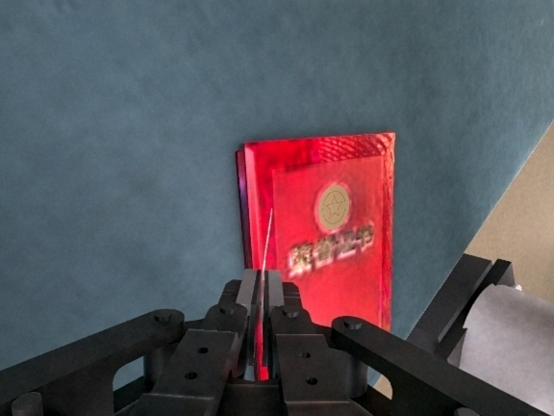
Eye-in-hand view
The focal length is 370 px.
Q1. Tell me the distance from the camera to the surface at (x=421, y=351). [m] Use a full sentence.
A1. The depth of the surface at (x=421, y=351) is 0.095 m.

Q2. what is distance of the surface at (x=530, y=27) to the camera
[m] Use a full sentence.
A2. The camera is separated from the surface at (x=530, y=27) by 0.447 m.

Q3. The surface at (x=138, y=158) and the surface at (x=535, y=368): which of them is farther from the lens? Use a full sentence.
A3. Of the surface at (x=138, y=158) and the surface at (x=535, y=368), the one sitting further away is the surface at (x=535, y=368).

